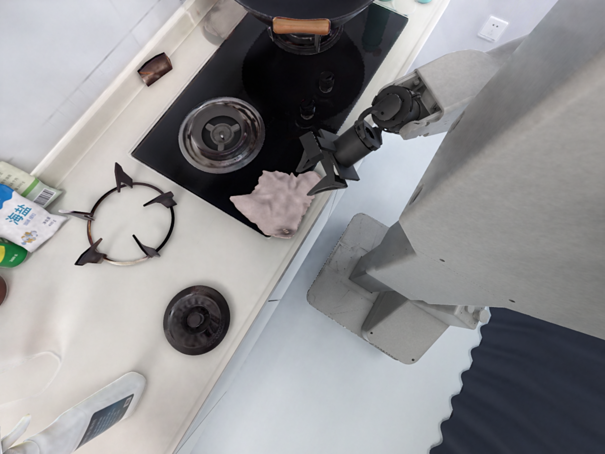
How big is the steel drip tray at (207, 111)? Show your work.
True span ≈ 21.4 cm
Endpoints: (178, 135), (264, 135)
Span in pixels = 264 − 178 = 86 px
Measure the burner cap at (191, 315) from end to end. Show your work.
True span ≈ 13.7 cm
Endpoints: (173, 297), (219, 343)
Span in pixels = √((219 − 173)² + (343 − 297)²) = 65 px
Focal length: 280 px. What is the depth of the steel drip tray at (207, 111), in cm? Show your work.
Depth = focal length × true span ÷ span in pixels = 280 × 21.4 ÷ 86 = 69.7 cm
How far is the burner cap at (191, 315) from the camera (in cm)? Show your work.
Depth = focal length × true span ÷ span in pixels = 280 × 13.7 ÷ 65 = 59.0 cm
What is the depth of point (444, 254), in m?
0.372
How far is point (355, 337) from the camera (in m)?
1.430
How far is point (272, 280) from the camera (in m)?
0.615
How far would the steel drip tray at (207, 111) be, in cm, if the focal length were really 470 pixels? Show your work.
Depth = focal length × true span ÷ span in pixels = 470 × 21.4 ÷ 86 = 117.0 cm
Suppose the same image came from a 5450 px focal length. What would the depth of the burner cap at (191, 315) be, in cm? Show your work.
Depth = focal length × true span ÷ span in pixels = 5450 × 13.7 ÷ 65 = 1148.7 cm
